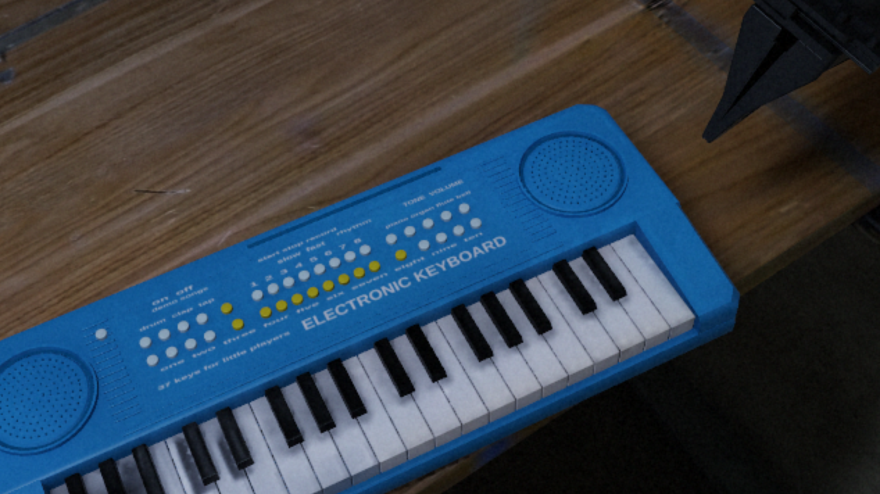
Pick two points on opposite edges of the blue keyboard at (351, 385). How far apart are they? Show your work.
Physical size ≈ 17.1 cm
Opposite edges: (285, 223), (394, 488)
Apparent size = √((394 - 285)² + (488 - 223)²) = 287 px
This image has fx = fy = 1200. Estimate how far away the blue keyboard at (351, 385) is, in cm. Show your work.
Depth = focal length · physical size / apparent size = 1200 · 17.1 / 287 = 71.5 cm
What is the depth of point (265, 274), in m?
0.699
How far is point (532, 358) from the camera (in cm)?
66.7
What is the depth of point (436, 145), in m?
0.807
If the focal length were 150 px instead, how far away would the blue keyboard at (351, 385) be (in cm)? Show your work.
Depth = focal length · physical size / apparent size = 150 · 17.1 / 287 = 8.9 cm
